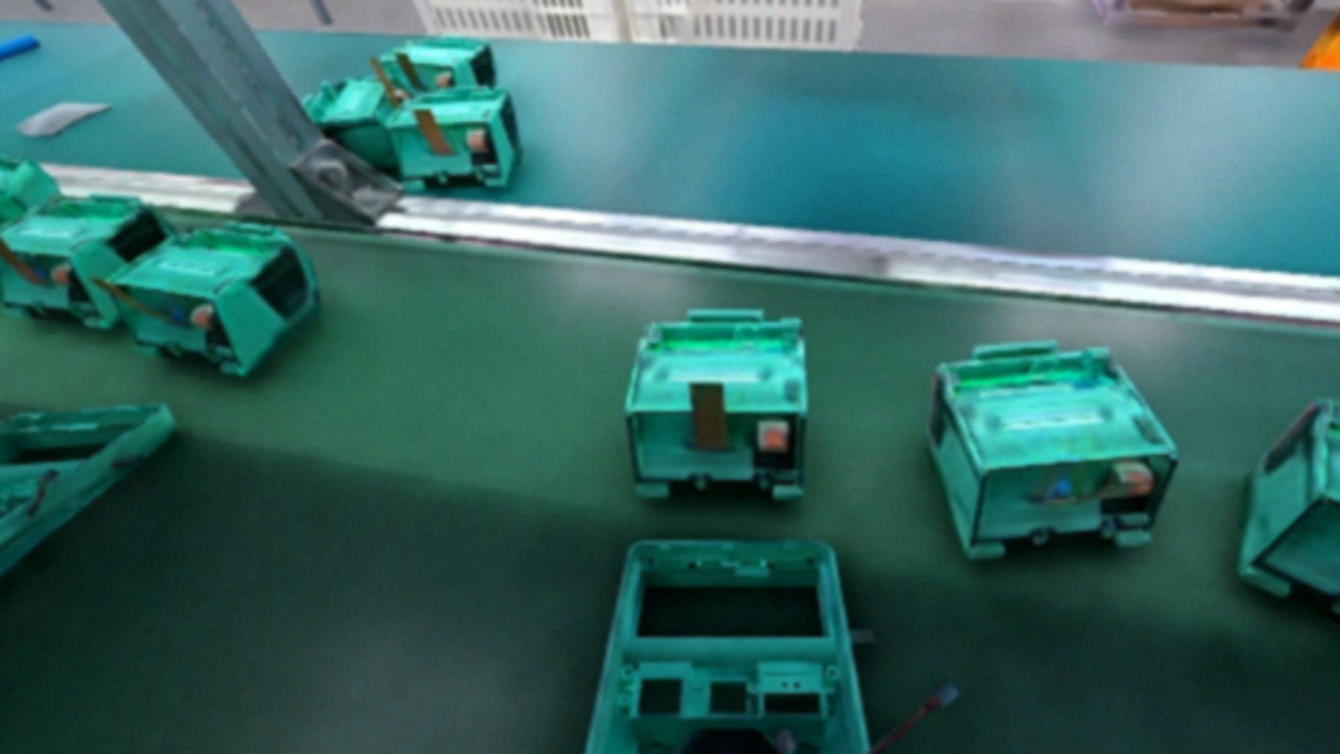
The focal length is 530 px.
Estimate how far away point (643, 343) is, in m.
0.237
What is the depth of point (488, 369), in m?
0.292
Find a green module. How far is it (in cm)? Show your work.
Position in the image: (1102, 476)
Endpoints: (1042, 340), (1059, 548)
Size in pixels = sqrt((1059 - 1042)^2 + (548 - 340)^2) = 209 px
Physical size ≈ 8.4 cm
Depth = focal length * physical size / size in pixels = 530 * 8.4 / 209 = 21.3 cm
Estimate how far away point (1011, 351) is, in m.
0.228
